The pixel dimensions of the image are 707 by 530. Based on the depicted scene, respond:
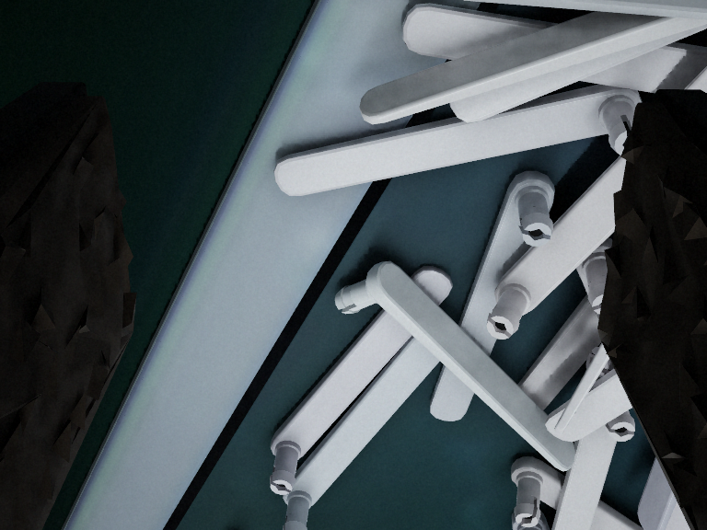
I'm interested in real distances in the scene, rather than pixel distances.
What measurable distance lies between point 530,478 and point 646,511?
0.042m

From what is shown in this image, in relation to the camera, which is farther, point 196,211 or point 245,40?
point 196,211

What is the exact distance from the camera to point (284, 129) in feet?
0.807

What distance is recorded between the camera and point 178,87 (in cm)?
25.0

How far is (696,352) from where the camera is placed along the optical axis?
0.060 metres

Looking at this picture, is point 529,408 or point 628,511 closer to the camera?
point 529,408

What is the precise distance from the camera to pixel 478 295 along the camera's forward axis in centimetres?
26.9

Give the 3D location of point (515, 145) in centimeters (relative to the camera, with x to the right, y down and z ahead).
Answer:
(4.5, -3.4, 23.6)

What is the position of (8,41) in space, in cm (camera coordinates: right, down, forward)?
(-10.1, -6.6, 24.6)

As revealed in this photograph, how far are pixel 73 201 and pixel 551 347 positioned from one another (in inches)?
9.22

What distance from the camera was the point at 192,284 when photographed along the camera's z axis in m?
0.283

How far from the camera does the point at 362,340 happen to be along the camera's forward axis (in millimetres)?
285

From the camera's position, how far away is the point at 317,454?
1.044ft

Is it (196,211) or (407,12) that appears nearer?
(407,12)

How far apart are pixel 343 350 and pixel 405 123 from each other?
90 mm

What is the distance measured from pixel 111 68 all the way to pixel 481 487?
207 mm

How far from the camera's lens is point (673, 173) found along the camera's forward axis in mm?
66
